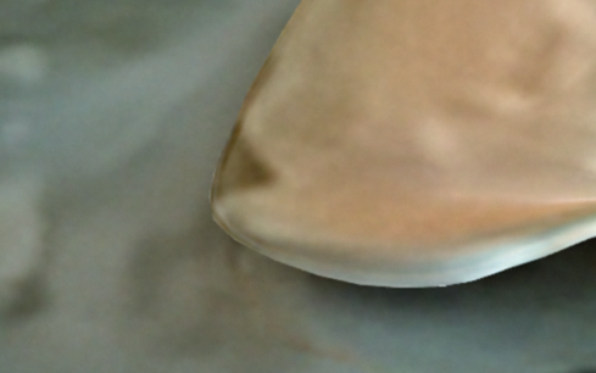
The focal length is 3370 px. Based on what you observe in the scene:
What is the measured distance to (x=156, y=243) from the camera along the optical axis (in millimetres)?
402

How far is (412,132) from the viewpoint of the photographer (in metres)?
0.409

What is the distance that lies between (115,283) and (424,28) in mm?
55

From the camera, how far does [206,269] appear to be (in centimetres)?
39.8

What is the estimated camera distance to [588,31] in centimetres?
41.9

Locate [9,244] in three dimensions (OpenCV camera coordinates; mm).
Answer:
(-34, 7, 402)

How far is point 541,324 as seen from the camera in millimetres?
391

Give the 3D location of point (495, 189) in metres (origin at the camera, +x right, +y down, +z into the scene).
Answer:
(0.023, 0.000, 0.392)

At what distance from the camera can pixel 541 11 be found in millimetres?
421

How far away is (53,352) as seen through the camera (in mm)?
388

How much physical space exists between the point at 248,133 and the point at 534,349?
43 mm

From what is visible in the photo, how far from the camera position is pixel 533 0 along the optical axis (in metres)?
0.422
